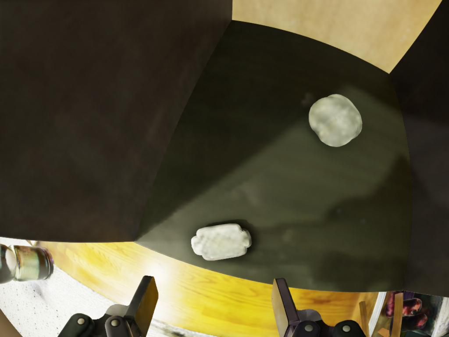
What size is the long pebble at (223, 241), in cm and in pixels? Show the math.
Physical size ≈ 5.3 cm
Endpoints: (191, 246), (251, 237)
Size in pixels = sqrt((251 - 191)^2 + (246 - 237)^2) = 61 px
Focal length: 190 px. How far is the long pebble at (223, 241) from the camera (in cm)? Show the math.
Depth = focal length * physical size / size in pixels = 190 * 5.3 / 61 = 16.5 cm
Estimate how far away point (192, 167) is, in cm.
19.6
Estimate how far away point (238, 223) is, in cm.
17.9
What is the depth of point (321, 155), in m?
0.201
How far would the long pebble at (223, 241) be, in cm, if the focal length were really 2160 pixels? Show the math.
Depth = focal length * physical size / size in pixels = 2160 * 5.3 / 61 = 187.7 cm
